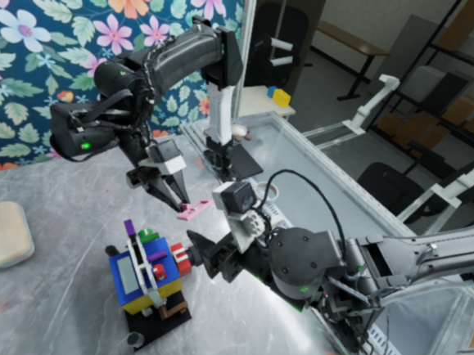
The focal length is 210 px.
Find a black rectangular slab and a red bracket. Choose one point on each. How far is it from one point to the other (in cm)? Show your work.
Black rectangular slab: pixel (143, 324), depth ≈ 46.1 cm
Red bracket: pixel (177, 250), depth ≈ 47.5 cm
Difference in the image plane ≈ 17.6 cm
Depth difference = 47.5 - 46.1 = 1.4 cm
Total distance = √(difference in the image plane² + depth difference²) = √(17.6² + 1.4²) = 17.7 cm
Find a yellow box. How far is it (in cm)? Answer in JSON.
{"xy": [141, 303], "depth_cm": 42.1}
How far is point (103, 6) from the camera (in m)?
0.56
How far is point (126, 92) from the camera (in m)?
0.30
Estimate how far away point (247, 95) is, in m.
1.38
